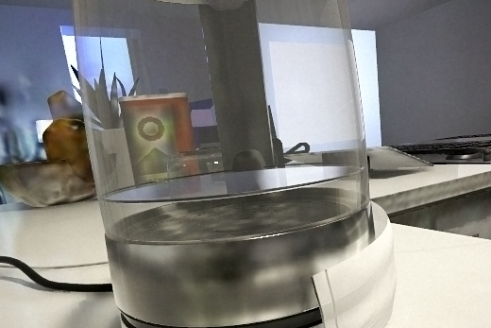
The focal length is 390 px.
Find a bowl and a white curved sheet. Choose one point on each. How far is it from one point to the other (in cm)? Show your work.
Bowl: pixel (22, 181), depth ≈ 85.2 cm
White curved sheet: pixel (363, 302), depth ≈ 17.6 cm
Gap across the image ≈ 64.1 cm
Depth gap = 85.2 - 17.6 = 67.6 cm
Straight-line distance = sqrt(gap across the image^2 + depth gap^2) = sqrt(64.1^2 + 67.6^2) = 93.2 cm
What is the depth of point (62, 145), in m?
0.85
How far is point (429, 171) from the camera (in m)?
0.83
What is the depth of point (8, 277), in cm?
36.2
